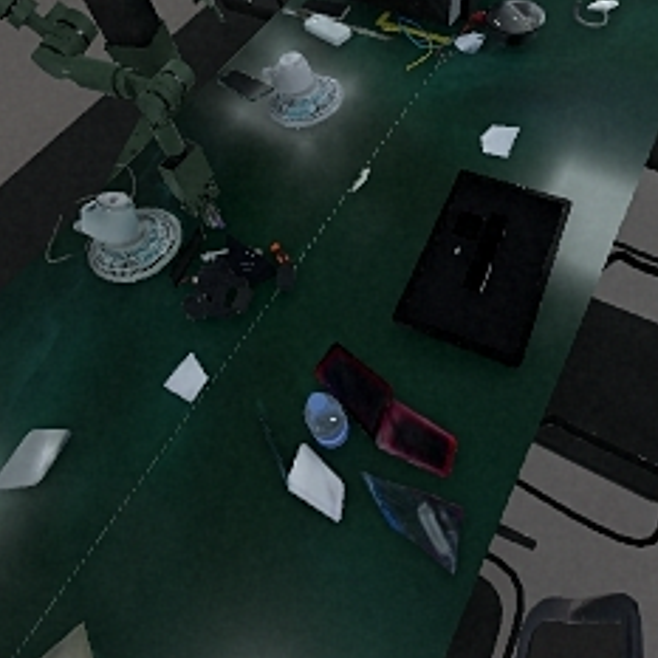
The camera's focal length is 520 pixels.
Which is the far one, the dark red case seen at (405, 433) or the surface at (131, 1)?
Answer: the surface at (131, 1)
please estimate depth for the black monitor back shell seen at (470, 283)
Answer: 1116 mm
How far from the camera would you say the surface at (264, 425) is?
Answer: 1067 mm
What distance separates the surface at (187, 379) from the camera?
Answer: 1149 mm
